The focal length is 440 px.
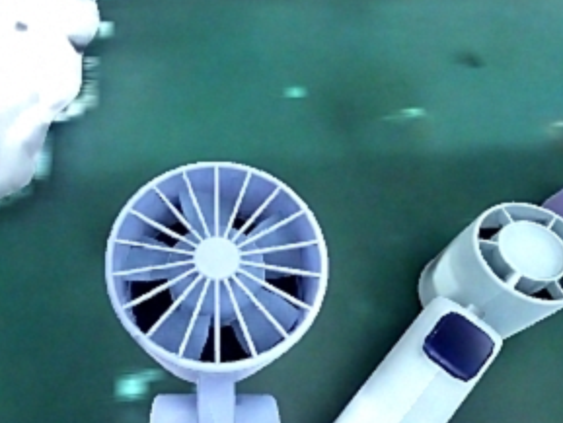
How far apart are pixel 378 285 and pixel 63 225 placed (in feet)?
0.617

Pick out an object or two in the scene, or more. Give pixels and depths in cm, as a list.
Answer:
- fan (191, 246): 10.4 cm

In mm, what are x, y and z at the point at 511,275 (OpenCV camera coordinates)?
(96, 30, 204)

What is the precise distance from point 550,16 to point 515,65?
7.1 cm

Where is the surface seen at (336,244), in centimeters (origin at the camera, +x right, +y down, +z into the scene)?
(2.9, 2.2, 26.7)

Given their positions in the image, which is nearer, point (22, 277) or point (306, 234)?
point (306, 234)

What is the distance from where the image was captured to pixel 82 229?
9.70 inches

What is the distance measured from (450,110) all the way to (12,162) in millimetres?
294

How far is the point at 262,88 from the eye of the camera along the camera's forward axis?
33.0 centimetres

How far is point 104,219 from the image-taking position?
0.828 ft

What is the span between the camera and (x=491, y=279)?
20.3 centimetres

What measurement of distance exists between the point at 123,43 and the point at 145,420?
0.900 ft

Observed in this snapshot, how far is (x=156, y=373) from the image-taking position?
20.8 cm

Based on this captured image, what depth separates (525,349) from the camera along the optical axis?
0.813 feet

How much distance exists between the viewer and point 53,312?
0.216 meters

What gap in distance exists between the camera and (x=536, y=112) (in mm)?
350

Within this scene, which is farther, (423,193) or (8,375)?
(423,193)

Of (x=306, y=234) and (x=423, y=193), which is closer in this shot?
(x=306, y=234)
